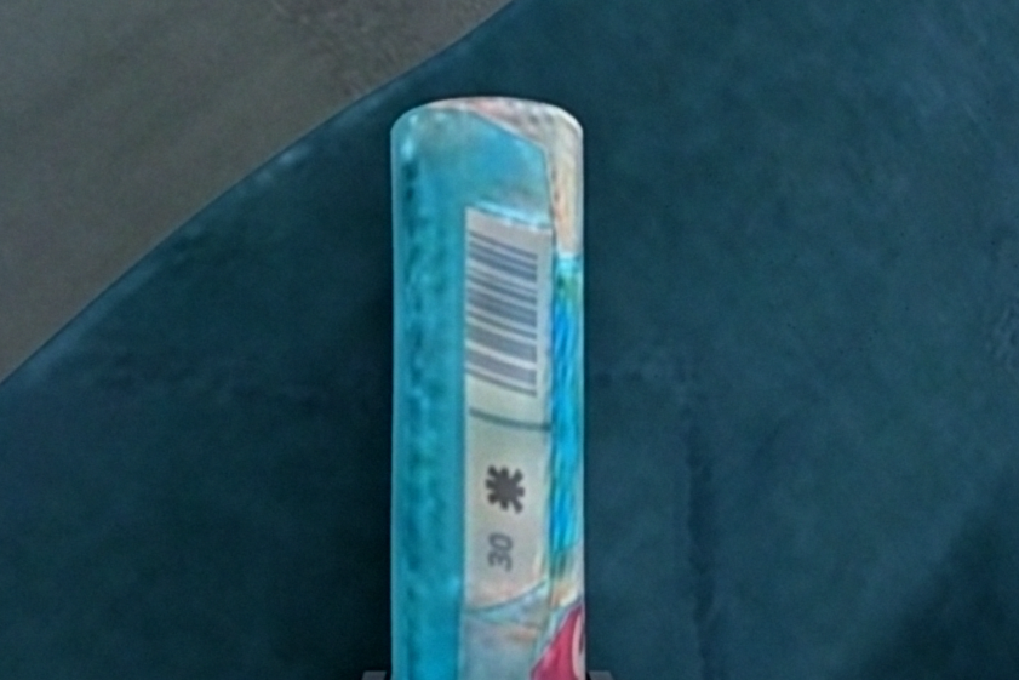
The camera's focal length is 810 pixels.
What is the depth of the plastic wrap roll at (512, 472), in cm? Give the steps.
True size: about 4.2 cm
Opposite edges: (392, 473), (582, 472)
Size in pixels = sqrt((582 - 392)^2 + (473 - 472)^2) = 190 px
Depth = focal length * true size / size in pixels = 810 * 4.2 / 190 = 17.9 cm
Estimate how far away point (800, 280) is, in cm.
28.4
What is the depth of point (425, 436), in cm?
17.4
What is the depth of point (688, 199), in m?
0.27
